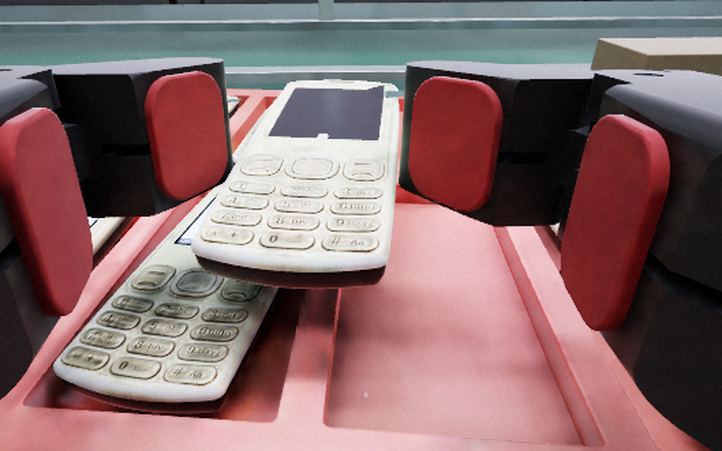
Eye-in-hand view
[request] How far does the camera sit from point (549, 391)? Say it as you would aloud.
[reply] fourteen centimetres
[request] How far does the camera sit from point (305, 130)? Say it as you would aloud.
[reply] seventeen centimetres
[request] How far does the camera sit from point (629, 29)? Say it as you would aloud.
[reply] ninety centimetres
[request] How far does the camera sit from point (702, 90)? Say it as you would aloud.
[reply] eight centimetres
[request] How far does the camera sit from point (321, 30)? Say it as you would aloud.
[reply] eighty-seven centimetres
[request] How far does the camera sit from point (309, 300)? Say it as you would aloud.
[reply] sixteen centimetres
